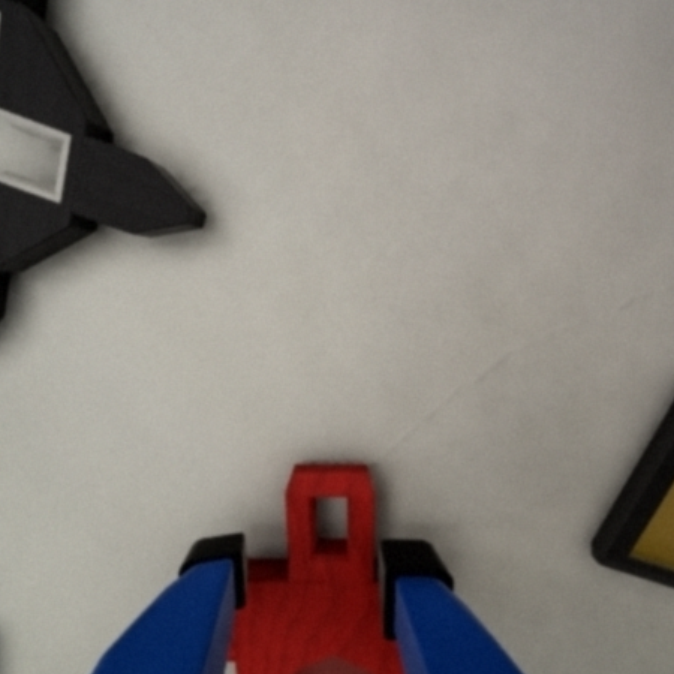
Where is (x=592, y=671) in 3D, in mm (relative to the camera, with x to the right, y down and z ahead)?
(71, 92, 87)

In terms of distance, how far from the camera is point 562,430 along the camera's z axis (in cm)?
7.6

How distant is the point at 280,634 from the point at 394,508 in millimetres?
42

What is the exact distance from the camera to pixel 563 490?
79 millimetres

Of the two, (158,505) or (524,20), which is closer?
(524,20)

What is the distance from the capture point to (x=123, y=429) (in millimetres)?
81

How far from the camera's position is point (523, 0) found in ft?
0.205

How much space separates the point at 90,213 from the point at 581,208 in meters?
0.095

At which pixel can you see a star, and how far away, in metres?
[59,116], 0.063 metres

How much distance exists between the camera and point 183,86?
68 millimetres

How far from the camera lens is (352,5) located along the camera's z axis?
2.53 inches

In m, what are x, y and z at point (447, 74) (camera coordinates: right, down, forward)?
(0.021, -0.049, 0.065)

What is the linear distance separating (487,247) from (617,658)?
11.6 cm

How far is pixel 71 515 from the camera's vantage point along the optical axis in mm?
86

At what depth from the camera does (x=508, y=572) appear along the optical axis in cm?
8.3

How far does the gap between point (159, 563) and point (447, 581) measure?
0.074 metres

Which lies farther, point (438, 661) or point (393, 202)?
point (393, 202)

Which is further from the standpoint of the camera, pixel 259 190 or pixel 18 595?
pixel 18 595
